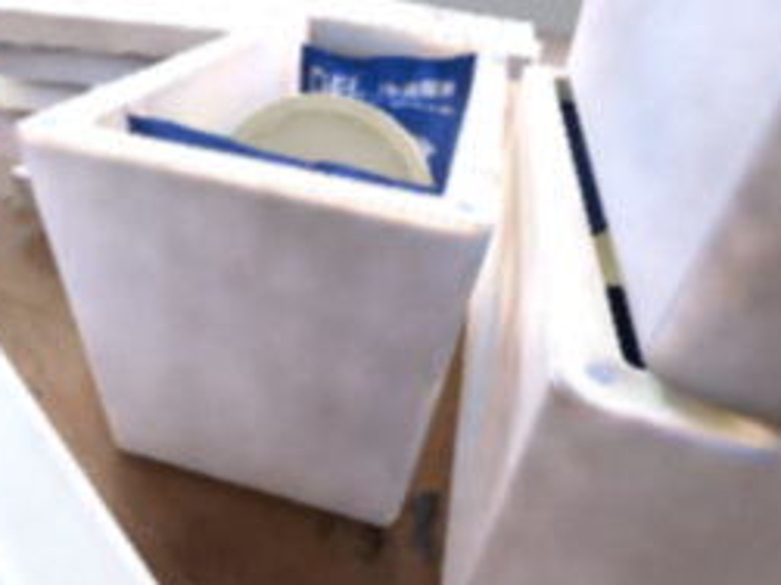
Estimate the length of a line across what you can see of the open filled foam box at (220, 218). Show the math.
Physical span ≈ 13.9 cm
Opposite edges: (25, 161), (472, 292)
Span in pixels = √((472 − 25)² + (292 − 161)²) = 466 px
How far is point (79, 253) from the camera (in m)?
0.18
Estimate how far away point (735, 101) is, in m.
0.09
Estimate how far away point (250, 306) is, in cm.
17.4
